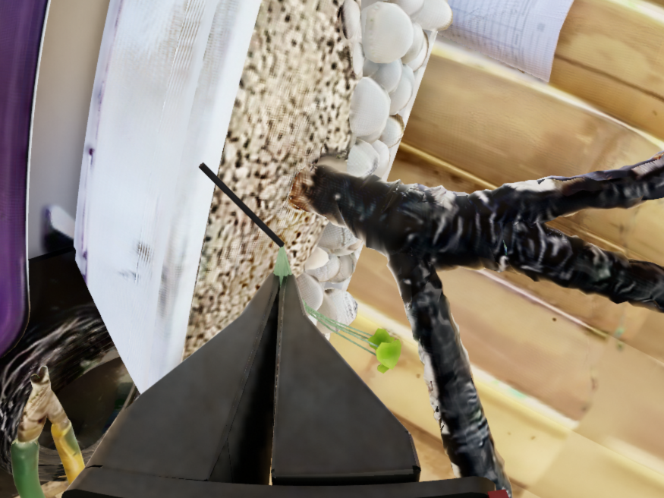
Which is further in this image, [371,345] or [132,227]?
[132,227]

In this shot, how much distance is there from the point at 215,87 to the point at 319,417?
8.4 centimetres

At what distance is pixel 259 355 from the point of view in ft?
0.311

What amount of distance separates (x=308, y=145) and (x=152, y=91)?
61mm

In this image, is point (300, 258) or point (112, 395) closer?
point (300, 258)

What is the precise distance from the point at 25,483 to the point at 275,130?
0.853 feet

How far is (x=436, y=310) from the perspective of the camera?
135 millimetres

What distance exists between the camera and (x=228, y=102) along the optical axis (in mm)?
119

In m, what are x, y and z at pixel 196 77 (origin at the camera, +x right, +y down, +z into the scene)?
(-0.041, -0.052, 0.132)

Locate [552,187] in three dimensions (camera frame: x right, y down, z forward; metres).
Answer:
(0.060, -0.016, 0.116)

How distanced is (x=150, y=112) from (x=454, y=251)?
4.55 inches

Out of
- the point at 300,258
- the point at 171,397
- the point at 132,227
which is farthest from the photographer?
the point at 300,258

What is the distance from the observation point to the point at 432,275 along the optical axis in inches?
5.48

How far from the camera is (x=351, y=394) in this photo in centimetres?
7.6

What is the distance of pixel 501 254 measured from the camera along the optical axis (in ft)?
0.416

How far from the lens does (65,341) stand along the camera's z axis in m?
0.249

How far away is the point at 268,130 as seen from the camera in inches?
5.64
